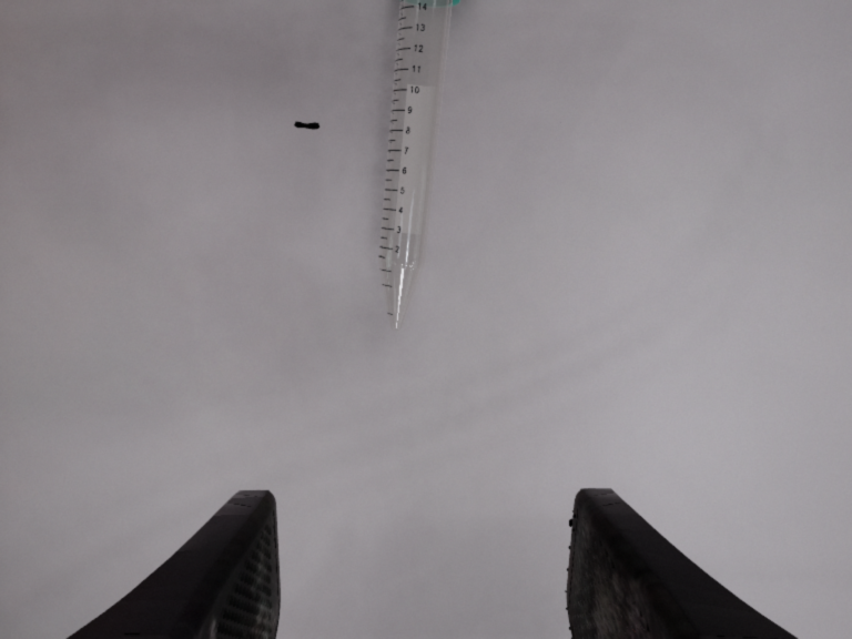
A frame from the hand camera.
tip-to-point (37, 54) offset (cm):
12.7 left; 7.5 up; 16.5 forward
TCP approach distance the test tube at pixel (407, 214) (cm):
13.6
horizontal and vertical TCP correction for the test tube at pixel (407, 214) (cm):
0.4 left; 2.6 up
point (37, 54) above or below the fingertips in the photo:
above
